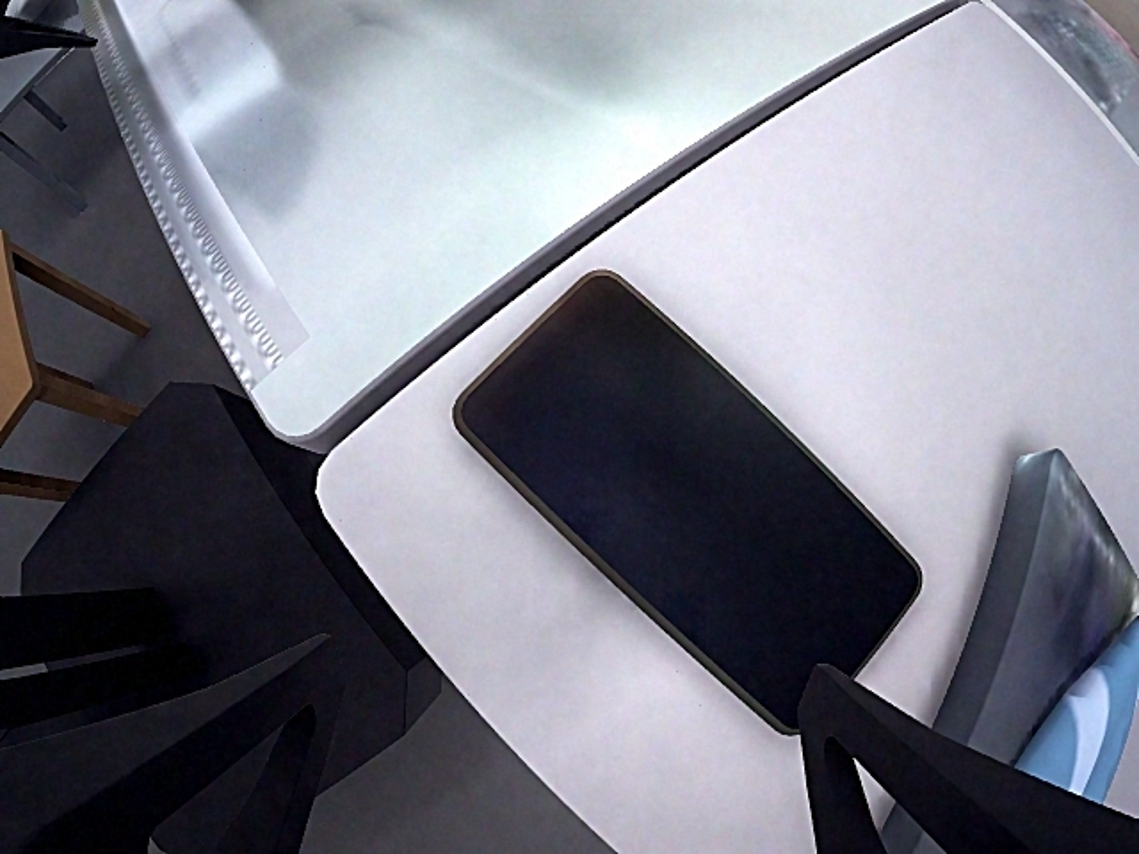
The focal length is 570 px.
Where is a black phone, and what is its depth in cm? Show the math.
Position in the image: (755, 538)
Opposite edges: (612, 582), (773, 414)
Apparent size = sqrt((773 - 612)**2 + (582 - 414)**2) = 233 px
Physical size ~ 7.6 cm
Depth = focal length * physical size / apparent size = 570 * 7.6 / 233 = 18.6 cm
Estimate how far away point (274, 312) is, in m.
0.199
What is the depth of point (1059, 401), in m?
0.189
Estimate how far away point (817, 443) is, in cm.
18.8
